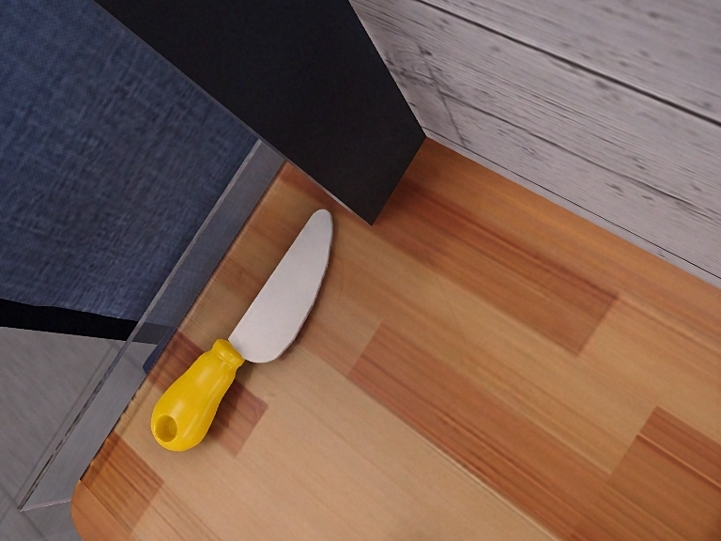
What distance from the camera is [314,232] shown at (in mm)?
273

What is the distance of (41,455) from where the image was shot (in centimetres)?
96.0

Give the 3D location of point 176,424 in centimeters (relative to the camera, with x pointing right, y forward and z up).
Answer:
(-8.1, 26.2, -6.8)

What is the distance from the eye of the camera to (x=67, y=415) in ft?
3.144

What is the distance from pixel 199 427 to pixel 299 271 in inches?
3.22

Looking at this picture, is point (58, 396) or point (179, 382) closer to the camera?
point (179, 382)

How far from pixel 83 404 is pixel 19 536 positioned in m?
0.231

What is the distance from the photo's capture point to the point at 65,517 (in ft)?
3.025

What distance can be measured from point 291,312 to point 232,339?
30mm

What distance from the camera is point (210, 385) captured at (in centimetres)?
26.4

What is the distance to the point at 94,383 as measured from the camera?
952 millimetres

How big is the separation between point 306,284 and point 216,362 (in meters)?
0.053

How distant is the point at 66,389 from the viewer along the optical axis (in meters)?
0.969

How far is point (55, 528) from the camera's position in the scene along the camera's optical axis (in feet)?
3.032

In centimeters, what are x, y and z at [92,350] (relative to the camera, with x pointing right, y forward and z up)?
(-43.5, 96.6, -13.0)

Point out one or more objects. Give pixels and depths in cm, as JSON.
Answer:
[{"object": "knife", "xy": [194, 412], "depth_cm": 26.2}]

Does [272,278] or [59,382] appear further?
[59,382]
